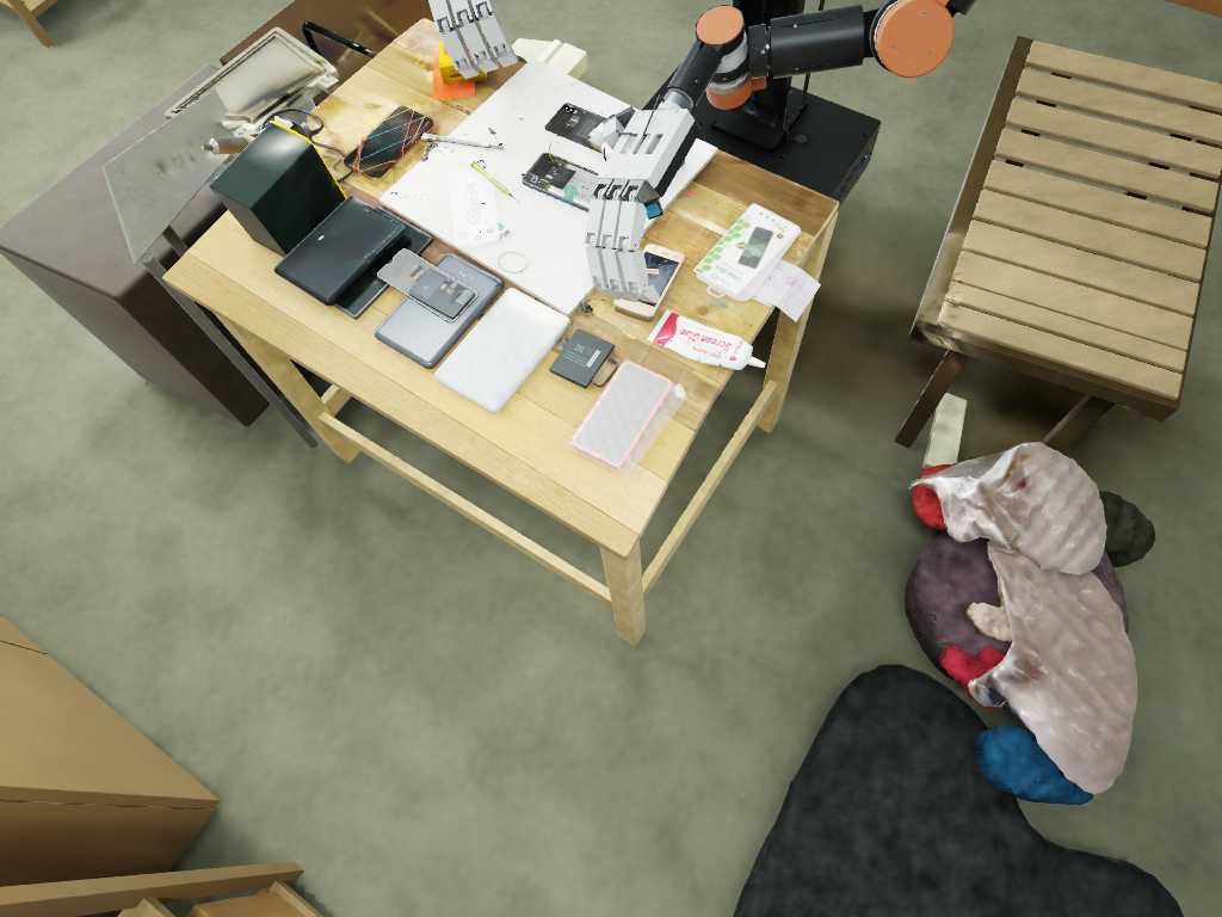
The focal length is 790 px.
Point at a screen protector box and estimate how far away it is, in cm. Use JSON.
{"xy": [761, 234], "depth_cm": 125.4}
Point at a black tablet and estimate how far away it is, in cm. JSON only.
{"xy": [325, 272], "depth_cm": 124.6}
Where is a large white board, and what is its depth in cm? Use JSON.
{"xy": [522, 110], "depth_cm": 139.8}
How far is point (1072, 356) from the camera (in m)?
1.35
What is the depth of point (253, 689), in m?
1.75
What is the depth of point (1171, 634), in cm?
169.5
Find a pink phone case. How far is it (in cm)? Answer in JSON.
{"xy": [627, 406], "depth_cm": 113.5}
